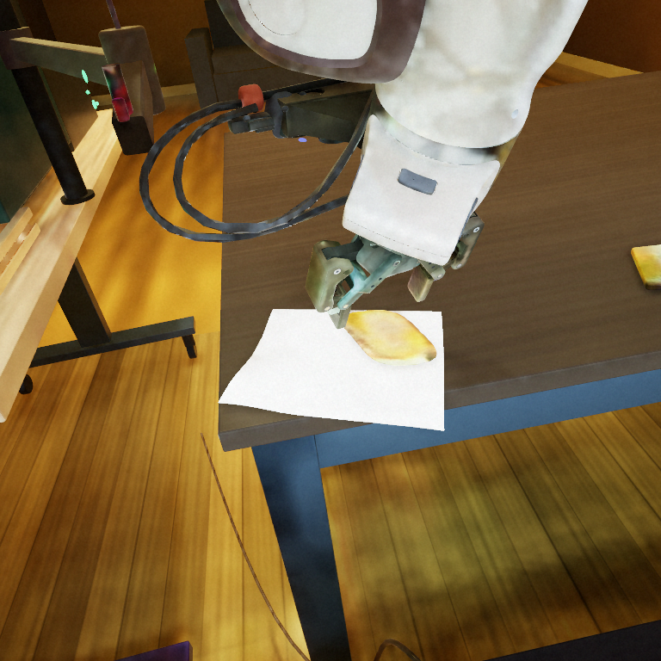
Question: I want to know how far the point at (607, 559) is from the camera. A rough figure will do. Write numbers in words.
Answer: forty-one inches

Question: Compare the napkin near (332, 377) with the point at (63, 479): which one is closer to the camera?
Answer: the napkin near (332, 377)

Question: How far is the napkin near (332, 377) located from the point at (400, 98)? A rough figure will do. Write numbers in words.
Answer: ten inches

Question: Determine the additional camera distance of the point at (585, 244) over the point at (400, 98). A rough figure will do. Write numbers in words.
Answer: fourteen inches

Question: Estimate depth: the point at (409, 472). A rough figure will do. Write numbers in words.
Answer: fifty inches

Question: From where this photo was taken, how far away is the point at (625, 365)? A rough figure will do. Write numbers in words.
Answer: eighteen inches

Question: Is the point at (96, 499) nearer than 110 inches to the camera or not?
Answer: yes

